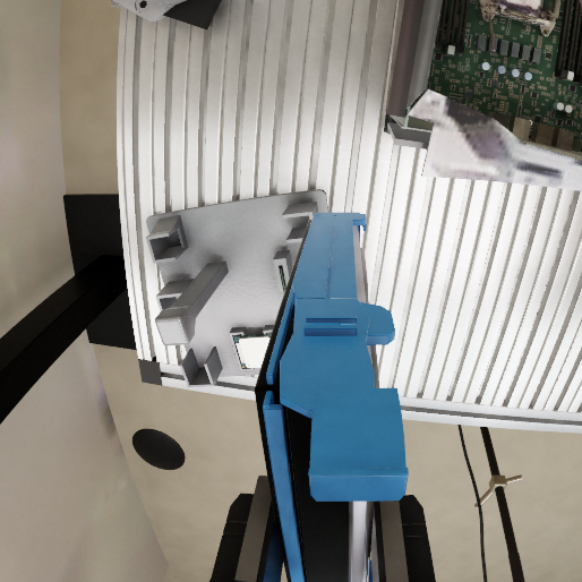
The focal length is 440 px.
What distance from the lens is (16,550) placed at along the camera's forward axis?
1115mm

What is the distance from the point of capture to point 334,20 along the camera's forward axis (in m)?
0.369

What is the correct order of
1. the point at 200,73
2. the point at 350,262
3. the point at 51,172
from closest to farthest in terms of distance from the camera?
the point at 350,262 < the point at 200,73 < the point at 51,172

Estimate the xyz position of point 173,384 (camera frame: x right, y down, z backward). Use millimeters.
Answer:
(-167, 128, -598)

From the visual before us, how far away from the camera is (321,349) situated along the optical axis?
9.0 centimetres

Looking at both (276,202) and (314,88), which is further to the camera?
(276,202)

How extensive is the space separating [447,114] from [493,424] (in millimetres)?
457

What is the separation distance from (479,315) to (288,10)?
391 mm

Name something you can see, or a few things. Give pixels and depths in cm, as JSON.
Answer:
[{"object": "blue drive caddy", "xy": [332, 477], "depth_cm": 6.0}]

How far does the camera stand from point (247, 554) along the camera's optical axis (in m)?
0.091

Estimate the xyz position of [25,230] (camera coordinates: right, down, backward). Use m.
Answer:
(-0.841, -0.203, -1.223)

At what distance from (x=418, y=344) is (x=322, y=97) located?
0.300 meters

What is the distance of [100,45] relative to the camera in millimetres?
1169

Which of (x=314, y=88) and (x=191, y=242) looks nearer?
(x=314, y=88)

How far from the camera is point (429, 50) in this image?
0.221 metres

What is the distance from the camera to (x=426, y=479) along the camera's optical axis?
1722 mm

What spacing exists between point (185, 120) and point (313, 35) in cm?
15.7

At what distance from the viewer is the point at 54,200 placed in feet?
4.439
